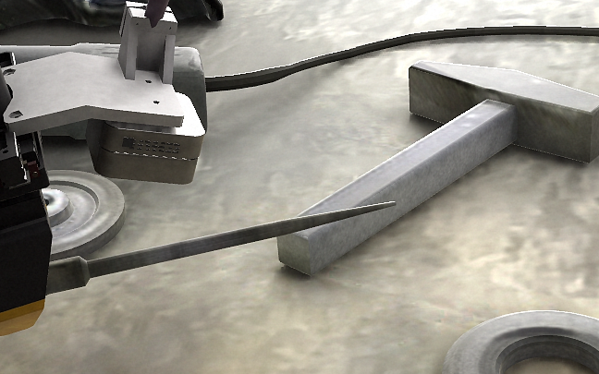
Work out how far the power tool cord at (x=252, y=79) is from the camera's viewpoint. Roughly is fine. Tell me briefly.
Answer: It's roughly 32 in from the lens.
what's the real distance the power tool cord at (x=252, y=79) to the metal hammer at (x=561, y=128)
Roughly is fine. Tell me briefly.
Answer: Straight line: 8 in.
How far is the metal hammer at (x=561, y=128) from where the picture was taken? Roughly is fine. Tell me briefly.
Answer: Maybe 29 in.
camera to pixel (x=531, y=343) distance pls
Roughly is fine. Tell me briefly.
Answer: About 23 in.
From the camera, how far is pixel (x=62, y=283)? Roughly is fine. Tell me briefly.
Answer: Close to 21 in.
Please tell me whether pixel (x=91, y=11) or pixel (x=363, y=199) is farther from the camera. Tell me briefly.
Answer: Pixel (x=91, y=11), I'd say.
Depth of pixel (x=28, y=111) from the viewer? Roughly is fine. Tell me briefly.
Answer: Depth: 19 in.
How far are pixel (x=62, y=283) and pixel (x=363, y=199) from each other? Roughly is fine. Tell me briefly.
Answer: 8 in or so.
